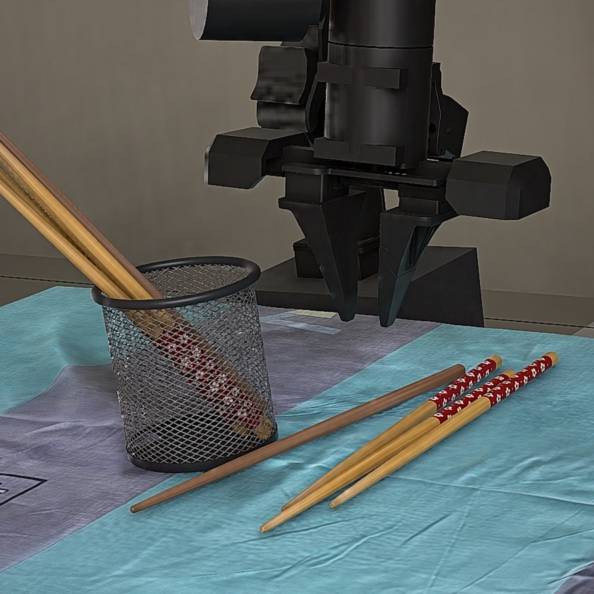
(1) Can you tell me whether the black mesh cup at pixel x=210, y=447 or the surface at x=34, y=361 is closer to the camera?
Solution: the black mesh cup at pixel x=210, y=447
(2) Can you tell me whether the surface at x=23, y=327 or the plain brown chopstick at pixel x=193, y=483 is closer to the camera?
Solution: the plain brown chopstick at pixel x=193, y=483
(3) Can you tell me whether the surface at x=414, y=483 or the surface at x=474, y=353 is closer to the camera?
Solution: the surface at x=414, y=483
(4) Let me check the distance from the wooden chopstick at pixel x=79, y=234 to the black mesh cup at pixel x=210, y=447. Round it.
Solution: 13 centimeters
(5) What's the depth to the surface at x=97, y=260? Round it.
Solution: 94 centimeters
